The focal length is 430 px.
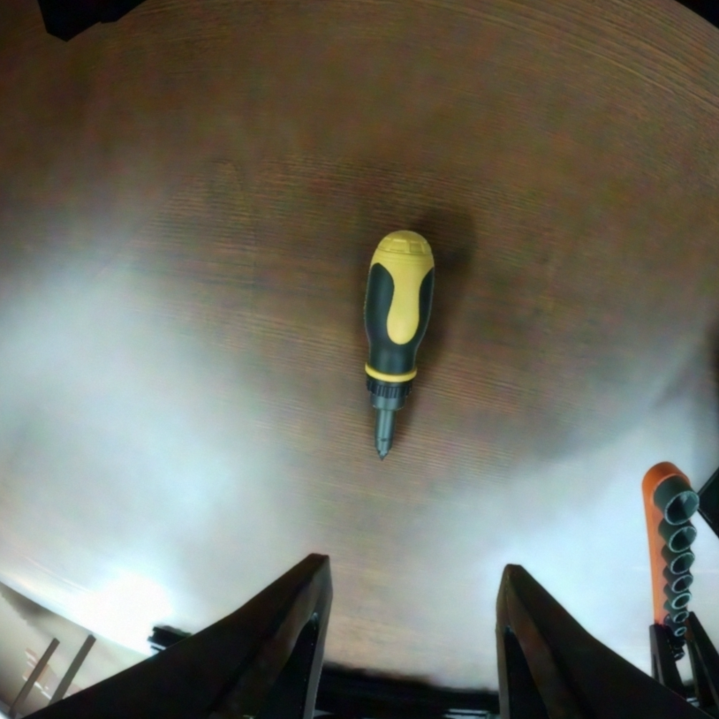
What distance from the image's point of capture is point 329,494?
252mm

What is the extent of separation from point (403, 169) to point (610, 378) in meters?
0.154

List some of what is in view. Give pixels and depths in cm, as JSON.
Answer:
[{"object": "orange socket strip", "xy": [657, 581], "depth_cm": 13.5}, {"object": "largest socket", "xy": [679, 497], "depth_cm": 12.3}]

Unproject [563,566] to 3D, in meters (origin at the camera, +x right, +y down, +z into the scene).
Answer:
(0.138, 0.141, 0.245)

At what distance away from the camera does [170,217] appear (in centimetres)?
21.6

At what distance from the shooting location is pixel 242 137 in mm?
199

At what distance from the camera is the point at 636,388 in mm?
203

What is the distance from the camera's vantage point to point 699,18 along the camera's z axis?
0.133 metres

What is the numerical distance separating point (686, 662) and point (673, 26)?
0.545 m

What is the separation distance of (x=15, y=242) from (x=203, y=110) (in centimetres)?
17.1

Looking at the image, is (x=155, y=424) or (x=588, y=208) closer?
(x=588, y=208)

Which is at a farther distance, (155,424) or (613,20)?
(155,424)

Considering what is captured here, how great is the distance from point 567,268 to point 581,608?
252 mm

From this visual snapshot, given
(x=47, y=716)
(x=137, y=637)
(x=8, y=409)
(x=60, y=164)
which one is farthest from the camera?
(x=137, y=637)

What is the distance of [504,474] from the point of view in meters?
0.231

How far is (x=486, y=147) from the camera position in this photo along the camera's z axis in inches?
7.22

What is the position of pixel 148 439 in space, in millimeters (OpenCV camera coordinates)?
(-142, 48, 261)

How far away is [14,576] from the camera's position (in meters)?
0.366
